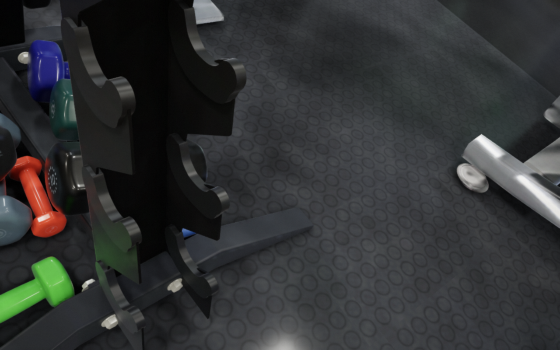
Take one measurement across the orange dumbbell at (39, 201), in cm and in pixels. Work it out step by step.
True size ≈ 12.3 cm
Endpoints: (21, 157), (53, 235)
Size in the image = √((53 - 21)² + (235 - 157)²) = 84 px
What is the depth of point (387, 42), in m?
1.225
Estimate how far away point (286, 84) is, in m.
0.993
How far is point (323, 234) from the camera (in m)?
0.771
